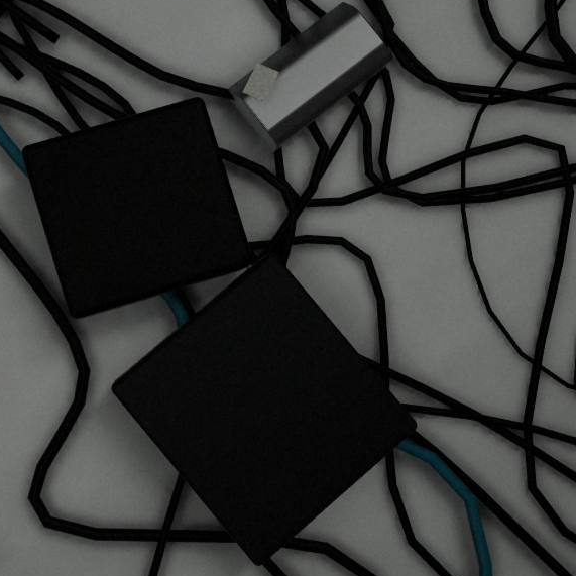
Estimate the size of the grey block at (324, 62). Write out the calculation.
Physical span ~ 10.2 cm
Endpoints: (248, 121), (371, 27)
Span in pixels = sqrt((371 - 248)**2 + (121 - 27)**2) = 155 px
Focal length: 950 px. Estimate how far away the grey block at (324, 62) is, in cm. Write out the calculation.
Distance from the camera = focal length * physical span / span in pixels = 950 * 10.2 / 155 = 62.5 cm
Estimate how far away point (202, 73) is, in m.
0.644
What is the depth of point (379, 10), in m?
0.644
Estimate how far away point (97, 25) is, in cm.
64.3
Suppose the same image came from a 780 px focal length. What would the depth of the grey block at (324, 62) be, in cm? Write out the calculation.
Distance from the camera = focal length * physical span / span in pixels = 780 * 10.2 / 155 = 51.3 cm
